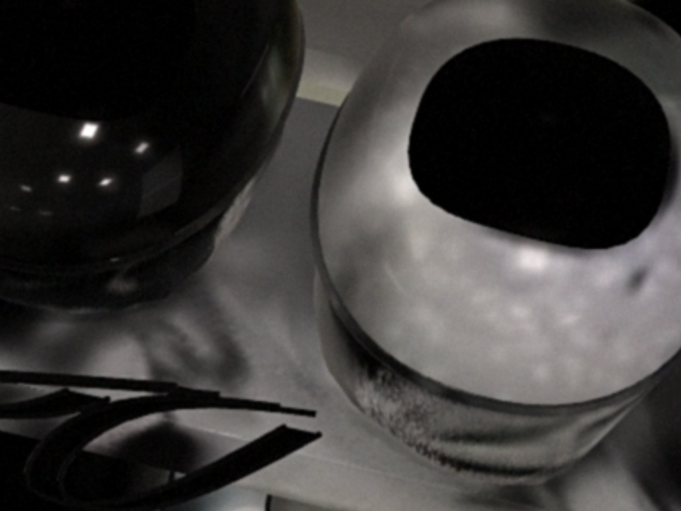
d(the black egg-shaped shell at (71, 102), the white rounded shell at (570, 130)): 0.343 metres
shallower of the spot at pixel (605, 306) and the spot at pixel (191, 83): the spot at pixel (605, 306)
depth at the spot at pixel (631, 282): 0.685 metres
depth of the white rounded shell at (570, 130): 0.720 metres
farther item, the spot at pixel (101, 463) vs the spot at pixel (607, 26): the spot at pixel (101, 463)
